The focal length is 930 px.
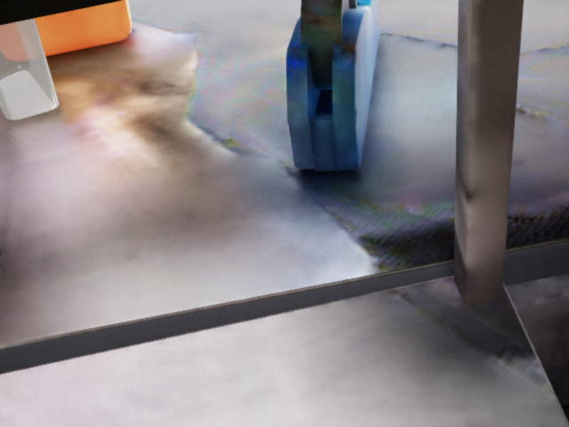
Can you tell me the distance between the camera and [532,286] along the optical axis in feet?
3.541

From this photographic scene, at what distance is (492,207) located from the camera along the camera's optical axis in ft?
1.803

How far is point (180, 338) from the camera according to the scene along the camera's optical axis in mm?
621

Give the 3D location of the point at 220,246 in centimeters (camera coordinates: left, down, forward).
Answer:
(5.1, 2.6, 73.4)

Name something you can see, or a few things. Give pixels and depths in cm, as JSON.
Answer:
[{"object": "blue tape dispenser", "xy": [339, 126], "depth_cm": 73.6}]

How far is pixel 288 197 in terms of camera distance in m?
0.764

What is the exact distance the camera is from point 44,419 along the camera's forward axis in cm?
58.9

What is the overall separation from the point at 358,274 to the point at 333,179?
0.348ft

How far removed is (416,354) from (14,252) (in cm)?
35.2

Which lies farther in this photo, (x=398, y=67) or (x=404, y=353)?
(x=398, y=67)

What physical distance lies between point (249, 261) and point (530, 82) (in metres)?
0.309

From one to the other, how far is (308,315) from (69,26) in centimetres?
45.7

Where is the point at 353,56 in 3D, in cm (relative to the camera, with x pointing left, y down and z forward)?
(-5.3, -12.1, 71.9)

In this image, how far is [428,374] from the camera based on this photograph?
578 millimetres

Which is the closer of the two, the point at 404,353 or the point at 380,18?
the point at 404,353

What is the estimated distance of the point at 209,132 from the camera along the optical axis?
32.82 inches

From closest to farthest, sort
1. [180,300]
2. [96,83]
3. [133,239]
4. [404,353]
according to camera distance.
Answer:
[404,353] < [180,300] < [133,239] < [96,83]

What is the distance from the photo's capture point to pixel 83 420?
585 mm
